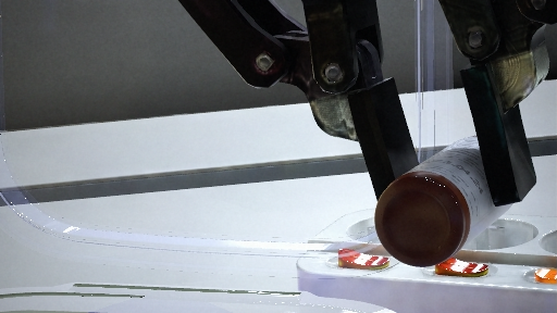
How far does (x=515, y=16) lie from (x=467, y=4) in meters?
0.01

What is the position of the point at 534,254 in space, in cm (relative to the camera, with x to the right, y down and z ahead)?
(10.0, 3.8, 68.5)

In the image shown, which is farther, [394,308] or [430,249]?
[394,308]

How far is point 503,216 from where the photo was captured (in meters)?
0.73

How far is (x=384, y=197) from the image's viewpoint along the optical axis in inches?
17.30

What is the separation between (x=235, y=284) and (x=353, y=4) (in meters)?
0.36

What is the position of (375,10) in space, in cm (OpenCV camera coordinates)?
(2.7, -4.0, 48.0)

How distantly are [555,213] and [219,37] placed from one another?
1.381ft

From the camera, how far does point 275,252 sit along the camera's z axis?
0.60 m

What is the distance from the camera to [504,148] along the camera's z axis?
453 millimetres

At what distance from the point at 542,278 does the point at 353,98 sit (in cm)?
22.8

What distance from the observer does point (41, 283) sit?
83.1 centimetres

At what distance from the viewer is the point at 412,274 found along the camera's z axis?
689mm

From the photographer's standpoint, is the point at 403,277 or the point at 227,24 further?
the point at 403,277

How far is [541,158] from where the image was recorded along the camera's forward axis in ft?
3.14

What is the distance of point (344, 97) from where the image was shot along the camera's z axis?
1.543 ft
